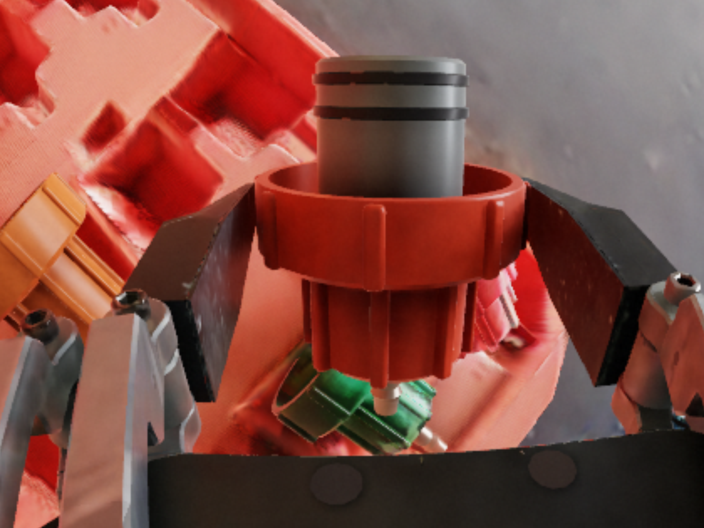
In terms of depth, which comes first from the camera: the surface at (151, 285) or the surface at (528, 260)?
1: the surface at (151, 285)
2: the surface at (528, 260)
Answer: 1
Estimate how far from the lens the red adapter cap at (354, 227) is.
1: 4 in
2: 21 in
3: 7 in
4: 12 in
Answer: 1
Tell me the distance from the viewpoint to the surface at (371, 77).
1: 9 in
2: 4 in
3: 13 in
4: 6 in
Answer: 2
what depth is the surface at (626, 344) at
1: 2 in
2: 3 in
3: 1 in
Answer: 2
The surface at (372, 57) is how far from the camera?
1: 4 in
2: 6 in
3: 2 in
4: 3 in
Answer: 1
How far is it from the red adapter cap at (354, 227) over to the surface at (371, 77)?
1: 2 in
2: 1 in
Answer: 2
